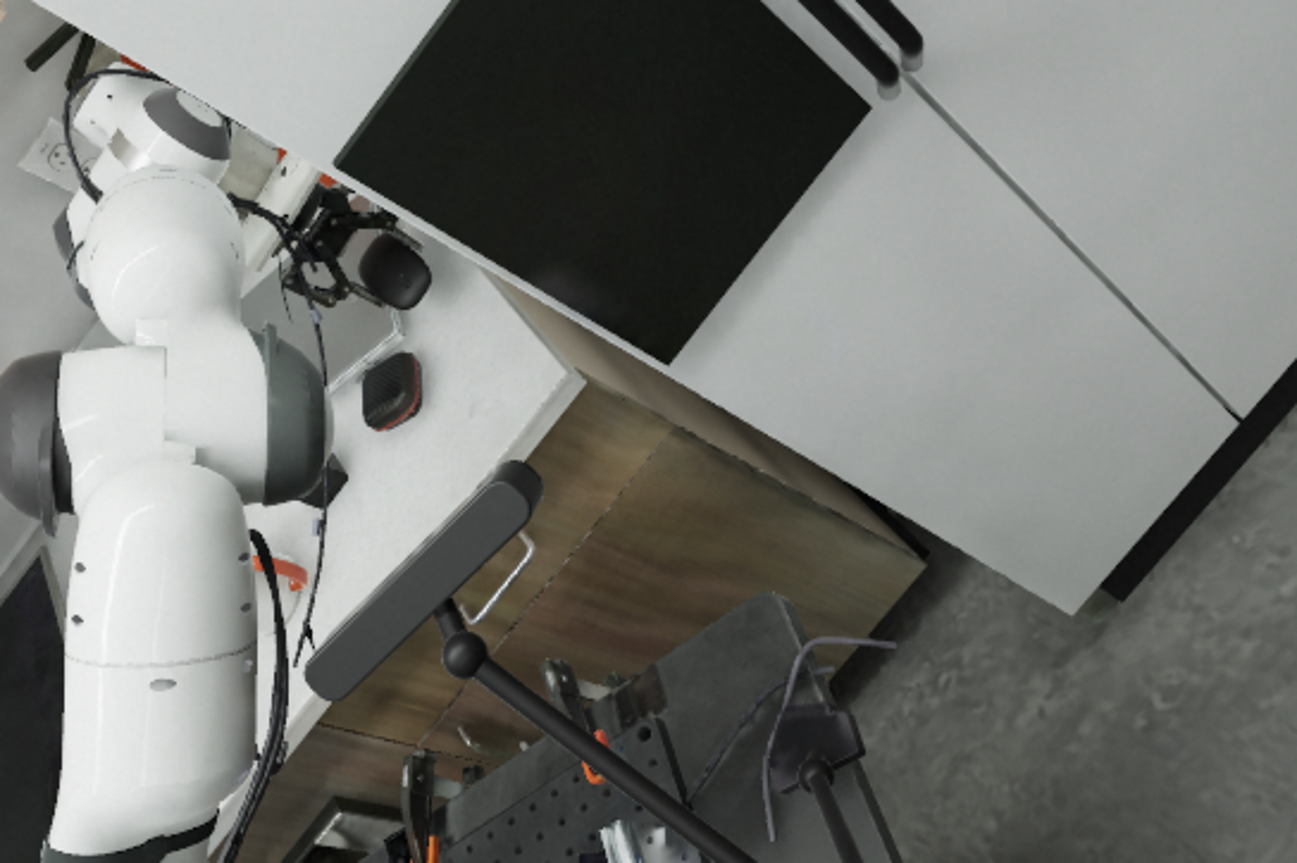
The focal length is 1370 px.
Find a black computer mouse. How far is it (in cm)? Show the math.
Pixel: (406, 268)
Edges: (374, 293), (414, 252)
Span in the image = √((414 - 374)² + (293 - 252)²) = 57 px
True span ≈ 6.0 cm
Depth = focal length × true span / span in the image = 1370 × 6.0 / 57 = 144.2 cm
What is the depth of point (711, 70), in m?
0.972
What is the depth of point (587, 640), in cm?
152.2
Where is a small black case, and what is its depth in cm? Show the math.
Pixel: (401, 380)
Edges: (393, 352), (393, 428)
Span in the image = 428 - 352 = 76 px
True span ≈ 7.8 cm
Depth = focal length × true span / span in the image = 1370 × 7.8 / 76 = 140.6 cm
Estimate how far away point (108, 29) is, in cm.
76.6
